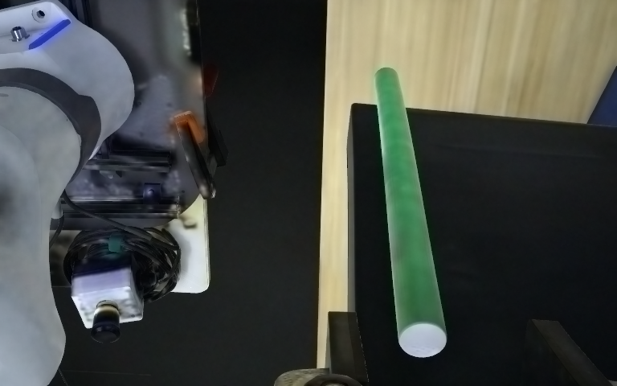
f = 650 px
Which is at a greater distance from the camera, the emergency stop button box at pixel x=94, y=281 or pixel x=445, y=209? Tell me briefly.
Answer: The emergency stop button box at pixel x=94, y=281 is further.
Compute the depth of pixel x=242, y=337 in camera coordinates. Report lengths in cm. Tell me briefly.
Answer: Around 202 cm.
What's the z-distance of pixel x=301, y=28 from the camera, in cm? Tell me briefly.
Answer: Roughly 149 cm from the viewpoint.
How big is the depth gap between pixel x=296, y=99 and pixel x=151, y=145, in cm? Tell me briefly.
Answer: 79 cm farther.
